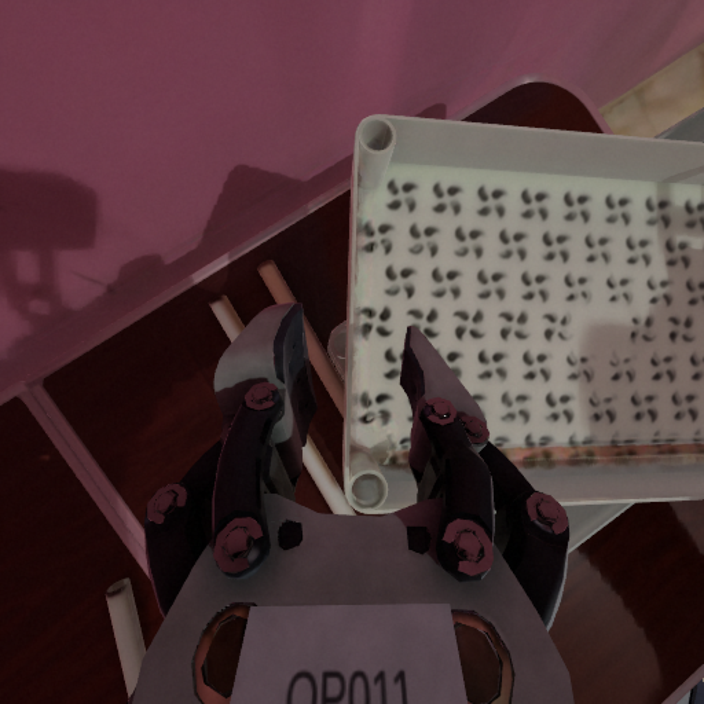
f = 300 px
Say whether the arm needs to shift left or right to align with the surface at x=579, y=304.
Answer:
right
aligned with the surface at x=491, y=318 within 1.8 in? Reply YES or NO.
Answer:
NO.
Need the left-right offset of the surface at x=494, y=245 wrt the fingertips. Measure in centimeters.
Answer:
7.8 right
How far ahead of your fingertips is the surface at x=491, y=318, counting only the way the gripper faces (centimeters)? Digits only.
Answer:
3.7
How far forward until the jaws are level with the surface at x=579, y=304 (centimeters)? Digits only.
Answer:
4.8
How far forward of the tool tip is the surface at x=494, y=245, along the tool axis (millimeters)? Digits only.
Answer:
69
